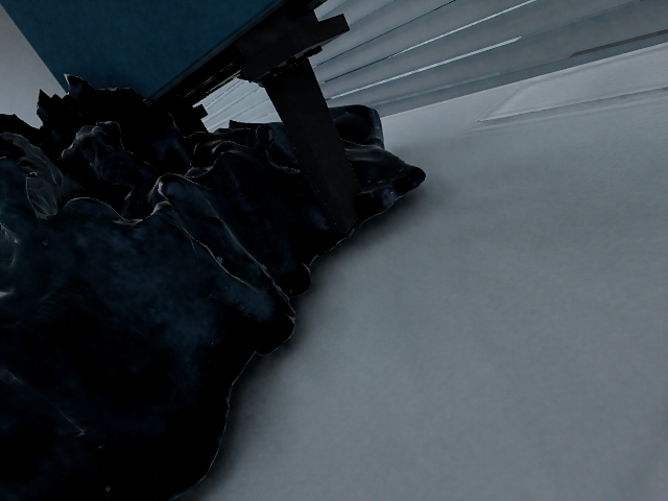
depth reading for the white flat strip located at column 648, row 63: 20 centimeters
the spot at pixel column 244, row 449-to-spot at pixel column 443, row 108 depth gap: 23 centimeters
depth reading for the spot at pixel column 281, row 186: 16 centimeters
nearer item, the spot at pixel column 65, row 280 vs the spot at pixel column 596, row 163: the spot at pixel column 65, row 280
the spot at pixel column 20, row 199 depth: 9 centimeters
